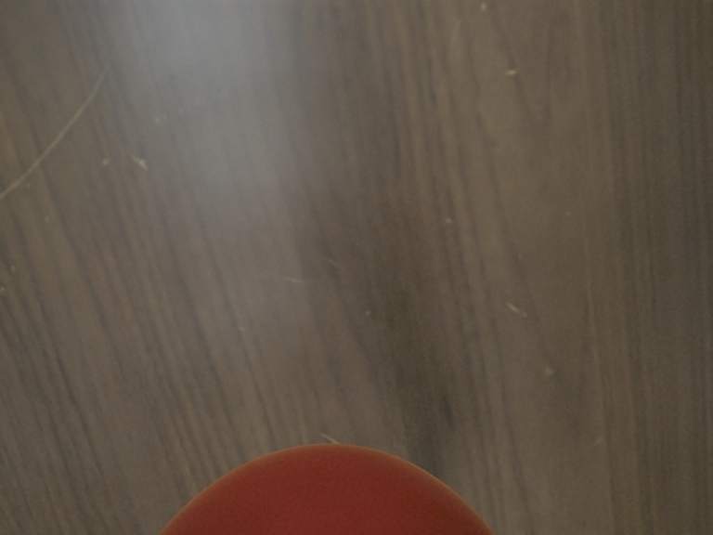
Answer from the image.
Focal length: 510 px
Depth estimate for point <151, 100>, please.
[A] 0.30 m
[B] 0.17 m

[B]

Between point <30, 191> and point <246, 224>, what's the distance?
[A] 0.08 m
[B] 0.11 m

[A]

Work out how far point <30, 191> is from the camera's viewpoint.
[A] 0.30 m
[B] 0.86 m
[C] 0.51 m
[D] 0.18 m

[D]

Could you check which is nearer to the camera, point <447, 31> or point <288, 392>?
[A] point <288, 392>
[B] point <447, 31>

[B]

